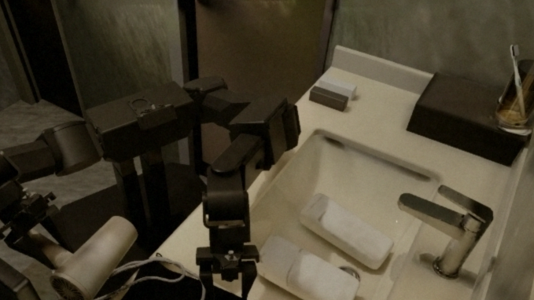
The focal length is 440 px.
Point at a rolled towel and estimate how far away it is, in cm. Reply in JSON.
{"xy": [276, 265], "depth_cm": 94.5}
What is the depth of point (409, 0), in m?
1.144
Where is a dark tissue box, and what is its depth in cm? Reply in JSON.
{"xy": [444, 114], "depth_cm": 106.1}
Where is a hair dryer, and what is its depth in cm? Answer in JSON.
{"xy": [71, 282], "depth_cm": 64.9}
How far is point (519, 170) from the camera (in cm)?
95.5
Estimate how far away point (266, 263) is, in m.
0.950
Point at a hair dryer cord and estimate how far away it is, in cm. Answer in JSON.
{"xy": [116, 271], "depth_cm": 83.2}
